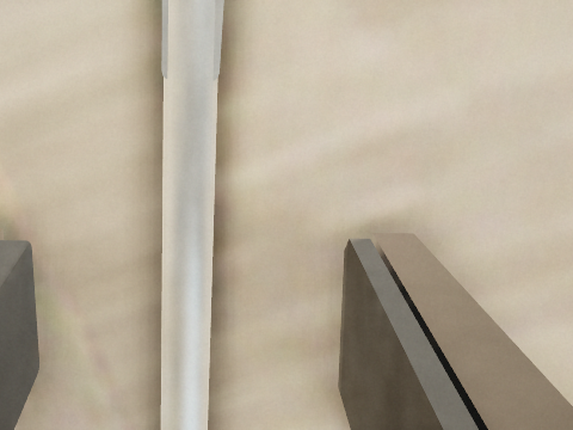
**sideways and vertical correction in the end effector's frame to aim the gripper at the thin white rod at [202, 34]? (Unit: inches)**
0.1in right; 1.0in up

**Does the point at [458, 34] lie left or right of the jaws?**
Right

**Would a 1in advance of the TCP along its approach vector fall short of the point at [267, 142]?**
No

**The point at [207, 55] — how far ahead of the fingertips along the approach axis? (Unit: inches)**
0.2in

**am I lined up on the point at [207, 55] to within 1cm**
No

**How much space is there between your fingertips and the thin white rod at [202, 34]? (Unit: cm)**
2.6cm

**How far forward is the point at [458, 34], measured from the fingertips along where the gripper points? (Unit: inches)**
0.5in

